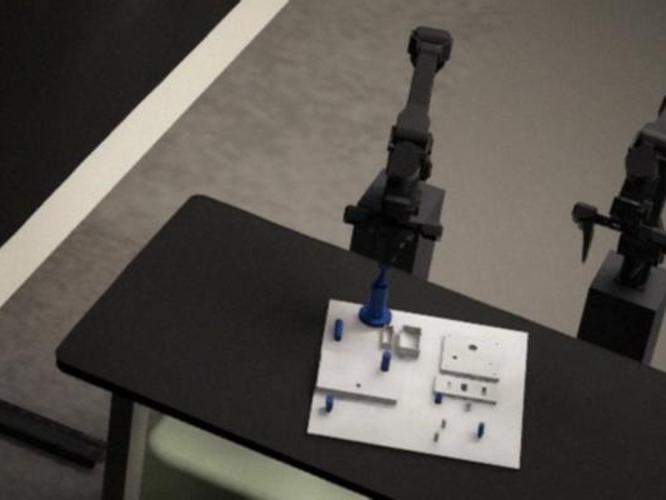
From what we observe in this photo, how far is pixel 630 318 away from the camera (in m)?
4.75

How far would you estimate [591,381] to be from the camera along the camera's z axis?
452.2 cm

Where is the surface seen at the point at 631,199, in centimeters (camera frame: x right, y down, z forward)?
(53.9, -9.1, 434.8)

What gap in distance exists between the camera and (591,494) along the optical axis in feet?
14.04

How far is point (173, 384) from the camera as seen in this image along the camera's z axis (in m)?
4.36

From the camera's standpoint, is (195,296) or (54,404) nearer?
(195,296)

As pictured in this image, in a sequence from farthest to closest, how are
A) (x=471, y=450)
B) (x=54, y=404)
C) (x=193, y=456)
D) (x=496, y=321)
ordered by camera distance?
(x=54, y=404) → (x=193, y=456) → (x=496, y=321) → (x=471, y=450)

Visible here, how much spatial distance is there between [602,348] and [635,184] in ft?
1.91

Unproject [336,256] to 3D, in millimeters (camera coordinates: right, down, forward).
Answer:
(7, 13, 4718)

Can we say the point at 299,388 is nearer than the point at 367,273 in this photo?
Yes

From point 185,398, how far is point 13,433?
1.20m

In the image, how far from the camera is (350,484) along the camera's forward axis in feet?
13.89

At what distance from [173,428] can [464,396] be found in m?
0.92

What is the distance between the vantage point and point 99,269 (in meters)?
5.96

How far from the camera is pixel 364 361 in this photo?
14.602ft

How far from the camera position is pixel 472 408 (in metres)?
4.41

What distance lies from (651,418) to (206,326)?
0.84m
